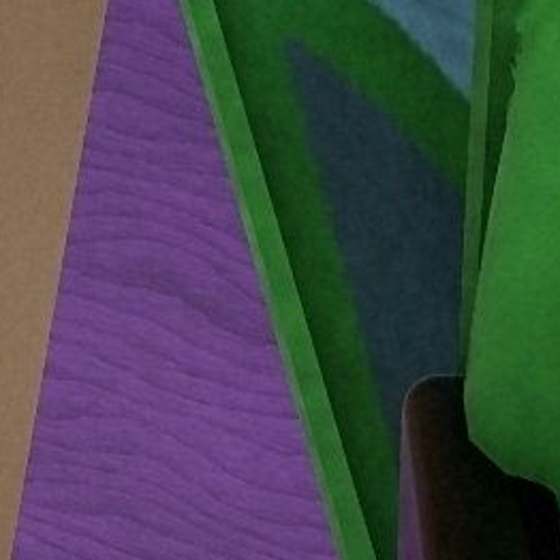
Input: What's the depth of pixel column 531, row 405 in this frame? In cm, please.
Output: 6.5 cm
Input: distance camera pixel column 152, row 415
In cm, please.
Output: 26.1 cm
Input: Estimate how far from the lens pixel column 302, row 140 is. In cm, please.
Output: 13.7 cm
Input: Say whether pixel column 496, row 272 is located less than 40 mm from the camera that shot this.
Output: no
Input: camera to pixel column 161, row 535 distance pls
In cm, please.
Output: 26.5 cm
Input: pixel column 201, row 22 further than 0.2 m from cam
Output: no
